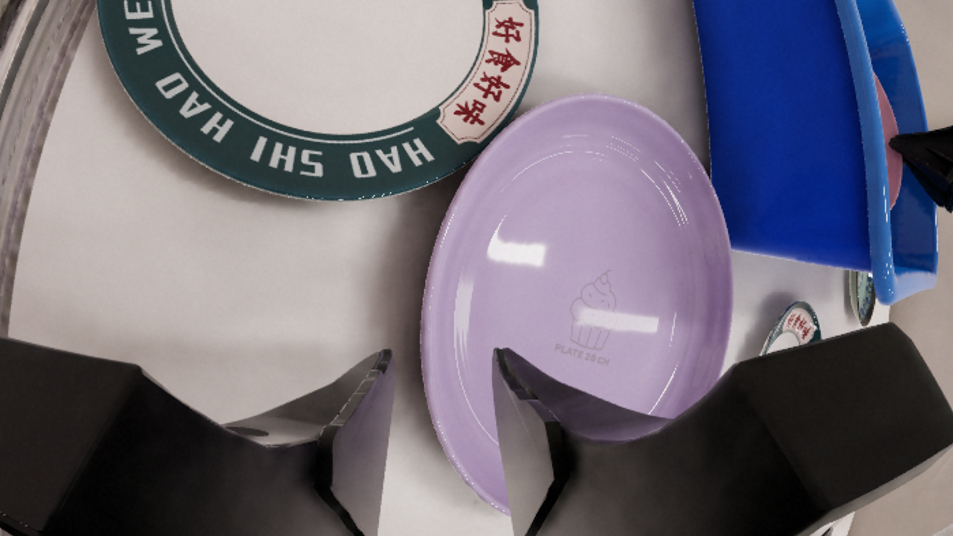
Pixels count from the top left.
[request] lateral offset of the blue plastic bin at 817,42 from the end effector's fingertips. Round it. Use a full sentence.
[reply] The lateral shift required before the jaws line up with the blue plastic bin is 8 in to the right.
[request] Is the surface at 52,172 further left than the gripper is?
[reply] Yep
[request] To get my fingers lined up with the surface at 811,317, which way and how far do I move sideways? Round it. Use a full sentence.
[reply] Seen from the wrist camera, the surface at 811,317 is offset from the fingertips by 13 in to the right.
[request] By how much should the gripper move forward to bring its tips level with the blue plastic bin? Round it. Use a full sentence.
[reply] Along the tool axis, the blue plastic bin sits beyond the tool tip by 5 in.
